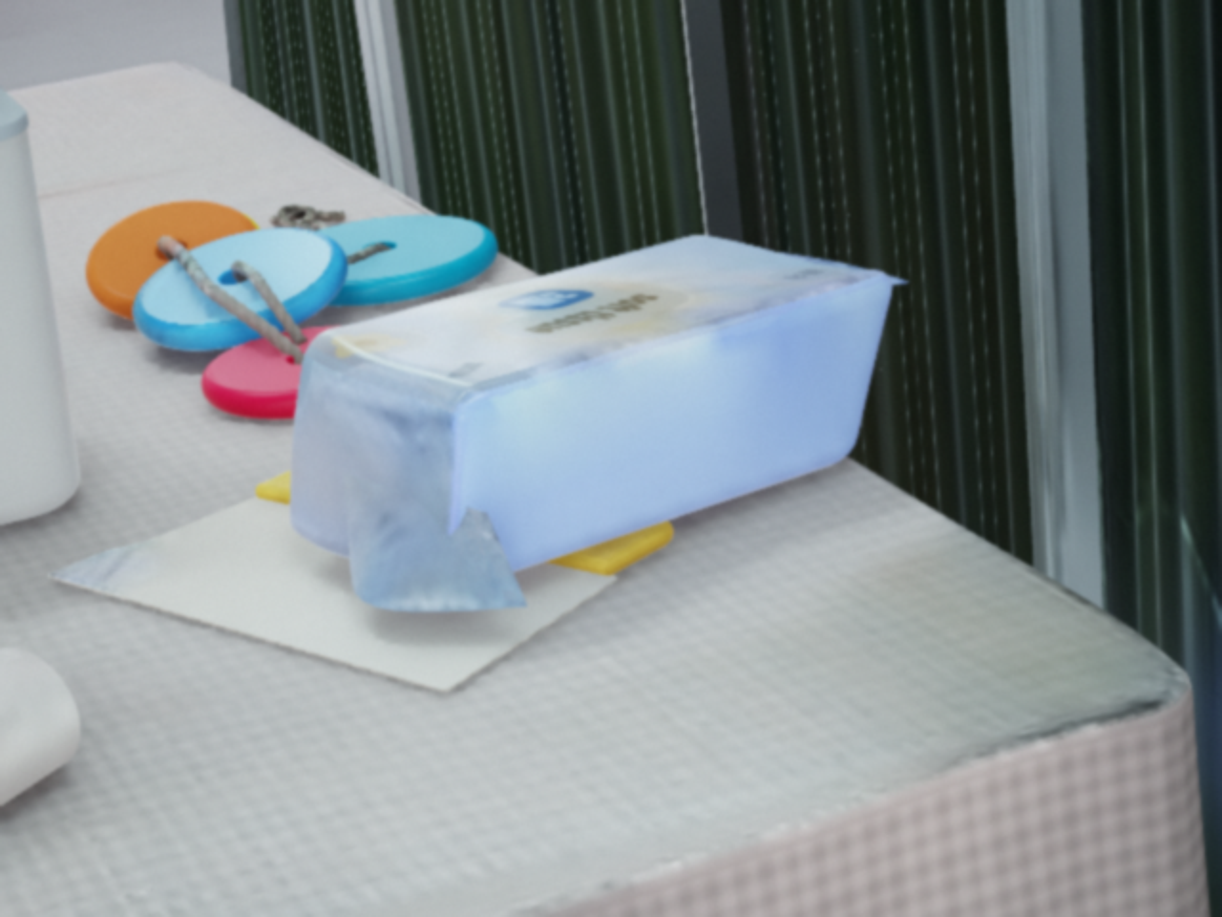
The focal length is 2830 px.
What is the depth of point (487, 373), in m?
1.024
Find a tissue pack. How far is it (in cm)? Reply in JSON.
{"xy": [598, 356], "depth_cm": 104.7}
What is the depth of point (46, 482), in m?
1.161
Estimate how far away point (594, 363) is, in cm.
104.4
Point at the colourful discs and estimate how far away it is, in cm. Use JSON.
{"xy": [407, 262], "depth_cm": 140.8}
